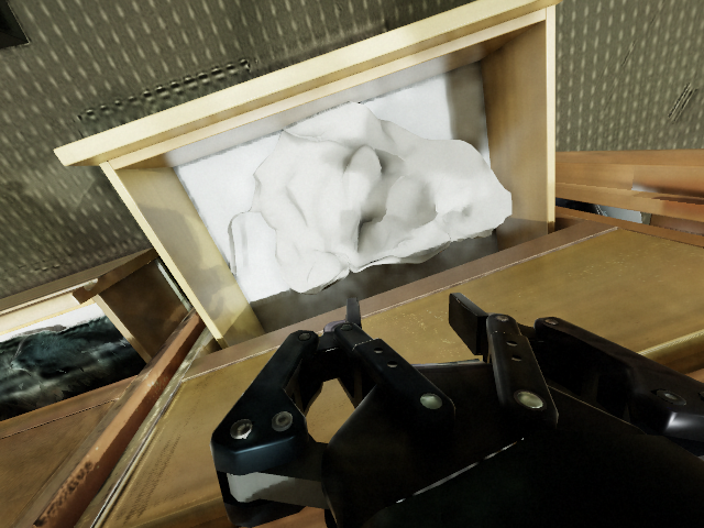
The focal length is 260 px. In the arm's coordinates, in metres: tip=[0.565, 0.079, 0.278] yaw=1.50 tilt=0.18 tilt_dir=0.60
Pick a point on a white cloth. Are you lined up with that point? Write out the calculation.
White cloth: at (374, 178)
Going straight down, the gripper lands at: (347, 212)
Error right in the image: about 0.047 m
Error up in the image: about 0.054 m
Image right, in the arm's axes = (cos(yaw), sin(yaw)) = (cos(1.50), sin(1.50)) = (0.071, 0.997)
Image up, in the arm's axes = (-sin(yaw), cos(yaw)) = (-0.997, 0.071)
Move = error right * image right + error up * image up = 0.047 * (0.071, 0.997) + 0.054 * (-0.997, 0.071) = (-0.051, 0.051) m
Goal = tip + move = (0.565, 0.079) + (-0.051, 0.051) = (0.514, 0.130) m
Length of the move = sqrt((-0.051)^2 + 0.051^2) = 0.072 m
Lined up (within 0.02 m)? 0.072 >= 0.02, so no
